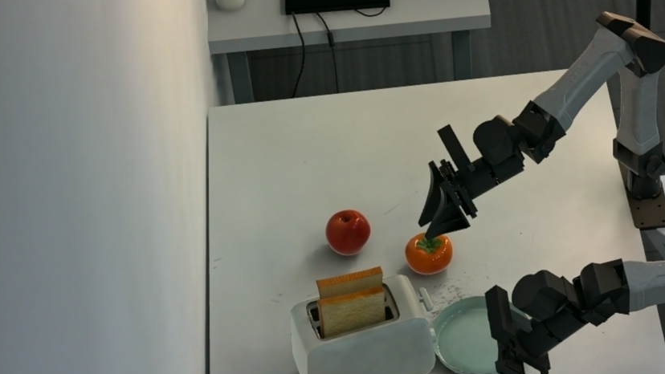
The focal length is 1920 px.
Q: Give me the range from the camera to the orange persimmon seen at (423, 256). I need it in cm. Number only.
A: 346
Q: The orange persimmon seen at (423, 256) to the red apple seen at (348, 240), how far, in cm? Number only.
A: 15
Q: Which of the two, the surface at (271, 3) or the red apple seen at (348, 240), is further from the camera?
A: surface at (271, 3)
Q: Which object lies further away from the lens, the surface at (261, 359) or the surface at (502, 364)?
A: surface at (261, 359)
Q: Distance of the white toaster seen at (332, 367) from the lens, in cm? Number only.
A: 322
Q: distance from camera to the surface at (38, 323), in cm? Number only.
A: 194
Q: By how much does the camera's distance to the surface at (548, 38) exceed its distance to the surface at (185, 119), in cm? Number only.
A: 160
